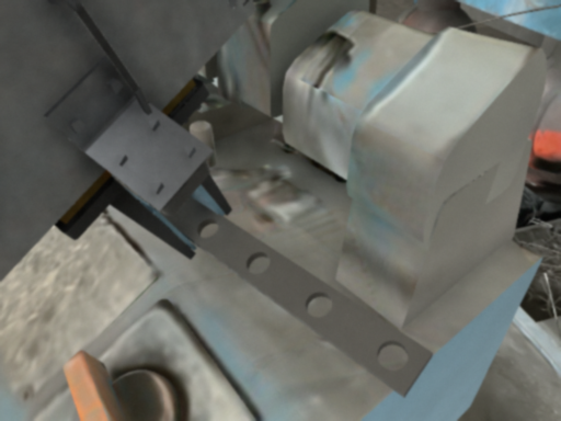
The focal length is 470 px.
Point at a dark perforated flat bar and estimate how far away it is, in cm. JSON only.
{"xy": [353, 330], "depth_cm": 18.5}
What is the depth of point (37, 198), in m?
0.154
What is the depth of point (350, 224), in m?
0.233
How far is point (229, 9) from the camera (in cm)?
17.8
